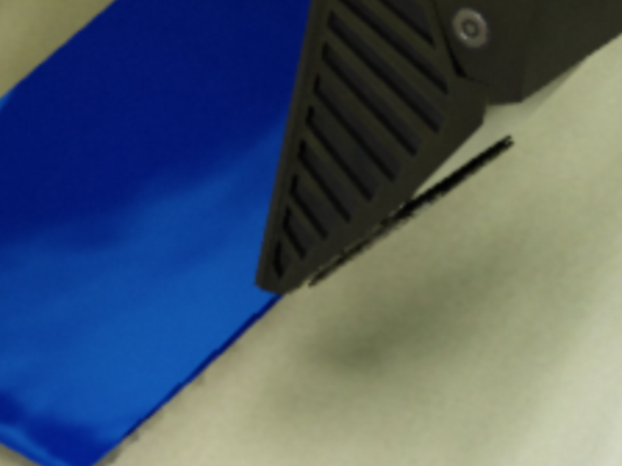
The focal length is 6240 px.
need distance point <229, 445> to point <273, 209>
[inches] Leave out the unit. 1.5
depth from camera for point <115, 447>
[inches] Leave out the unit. 30.0
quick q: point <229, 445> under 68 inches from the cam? yes
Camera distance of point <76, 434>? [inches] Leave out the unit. 29.9
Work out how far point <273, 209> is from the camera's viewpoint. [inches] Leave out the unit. 29.1
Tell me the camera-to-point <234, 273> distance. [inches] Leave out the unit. 30.7
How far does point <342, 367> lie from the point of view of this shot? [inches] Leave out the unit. 30.4
